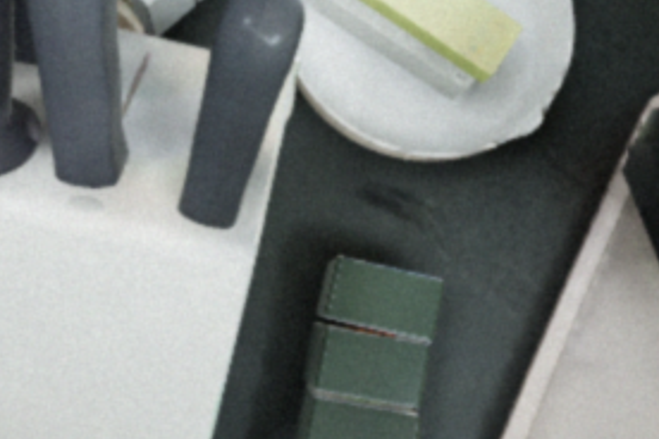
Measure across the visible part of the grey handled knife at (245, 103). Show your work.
Actual size ≈ 1.3 cm
Opposite edges: (203, 89), (272, 112)
Size in pixels = √((272 - 203)² + (112 - 89)²) = 73 px
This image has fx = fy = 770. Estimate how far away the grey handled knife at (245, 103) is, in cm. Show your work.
Distance = focal length × actual size / size in pixels = 770 × 1.3 / 73 = 13.7 cm
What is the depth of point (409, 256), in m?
0.304
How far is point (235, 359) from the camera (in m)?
0.285
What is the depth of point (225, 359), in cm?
18.9
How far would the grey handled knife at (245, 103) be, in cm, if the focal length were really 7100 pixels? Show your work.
Distance = focal length × actual size / size in pixels = 7100 × 1.3 / 73 = 126.4 cm
